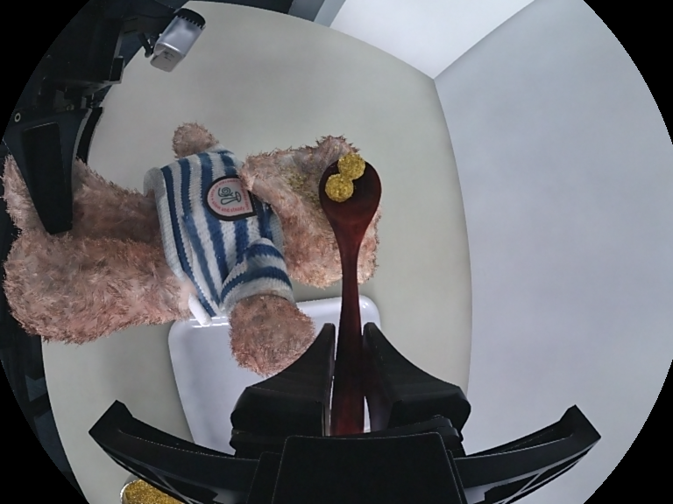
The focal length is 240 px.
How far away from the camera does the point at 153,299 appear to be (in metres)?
0.106

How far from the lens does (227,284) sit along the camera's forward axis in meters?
0.136

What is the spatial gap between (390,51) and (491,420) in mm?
888

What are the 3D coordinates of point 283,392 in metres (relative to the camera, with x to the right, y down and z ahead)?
(-0.014, 0.036, 0.054)

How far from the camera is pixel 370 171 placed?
0.161m

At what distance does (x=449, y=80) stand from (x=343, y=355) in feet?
2.352

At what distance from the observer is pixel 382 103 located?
42.1 centimetres

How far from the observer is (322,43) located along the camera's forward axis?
1.294 feet

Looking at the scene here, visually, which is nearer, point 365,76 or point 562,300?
point 562,300

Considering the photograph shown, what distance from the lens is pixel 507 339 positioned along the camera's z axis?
338mm

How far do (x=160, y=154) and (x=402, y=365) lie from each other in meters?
0.336

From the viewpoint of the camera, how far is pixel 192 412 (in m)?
0.193

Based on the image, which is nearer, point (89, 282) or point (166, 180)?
point (89, 282)

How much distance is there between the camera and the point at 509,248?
36.1 cm

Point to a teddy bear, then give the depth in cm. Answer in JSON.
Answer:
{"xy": [92, 274], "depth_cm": 7.9}

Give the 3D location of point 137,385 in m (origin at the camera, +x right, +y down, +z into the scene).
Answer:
(-0.226, 0.151, 0.180)

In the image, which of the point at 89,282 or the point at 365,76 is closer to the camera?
the point at 89,282

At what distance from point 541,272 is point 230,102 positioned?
55.2cm
